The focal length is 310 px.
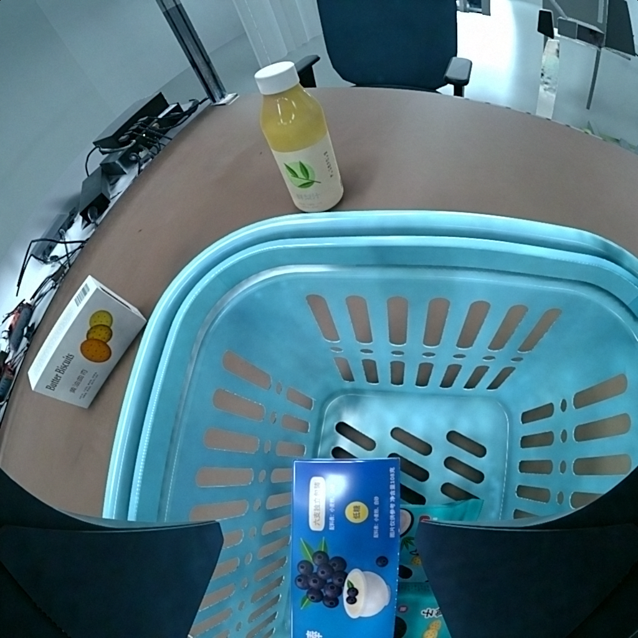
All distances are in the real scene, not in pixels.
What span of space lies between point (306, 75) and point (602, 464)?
1.248 metres

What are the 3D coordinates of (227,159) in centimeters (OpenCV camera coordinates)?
(-16.2, -28.3, 48.4)

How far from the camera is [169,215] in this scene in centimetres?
45.4

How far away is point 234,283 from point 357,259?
0.179 feet

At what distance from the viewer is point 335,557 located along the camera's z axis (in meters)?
0.136

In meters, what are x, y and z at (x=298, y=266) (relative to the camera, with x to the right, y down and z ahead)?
(-0.009, -0.023, 0.134)

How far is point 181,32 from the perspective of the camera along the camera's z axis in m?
0.434

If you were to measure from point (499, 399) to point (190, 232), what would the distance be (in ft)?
1.426

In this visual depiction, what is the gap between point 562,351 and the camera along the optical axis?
134mm

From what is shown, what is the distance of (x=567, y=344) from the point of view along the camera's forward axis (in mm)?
127

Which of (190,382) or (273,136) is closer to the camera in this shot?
(190,382)

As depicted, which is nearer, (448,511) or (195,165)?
(448,511)

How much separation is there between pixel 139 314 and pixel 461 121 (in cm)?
56.5

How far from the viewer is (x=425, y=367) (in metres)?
0.261

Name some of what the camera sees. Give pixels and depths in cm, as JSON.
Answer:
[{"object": "white narrow box", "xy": [95, 352], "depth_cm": 31.5}, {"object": "light blue plastic basket", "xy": [374, 263], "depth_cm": 12.2}, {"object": "blue box", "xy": [338, 537], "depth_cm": 14.1}, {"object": "yellow juice bottle", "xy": [312, 184], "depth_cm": 32.2}]

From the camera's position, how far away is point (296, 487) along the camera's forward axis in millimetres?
158

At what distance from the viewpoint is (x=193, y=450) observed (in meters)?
0.118

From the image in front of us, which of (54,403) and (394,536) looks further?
(54,403)
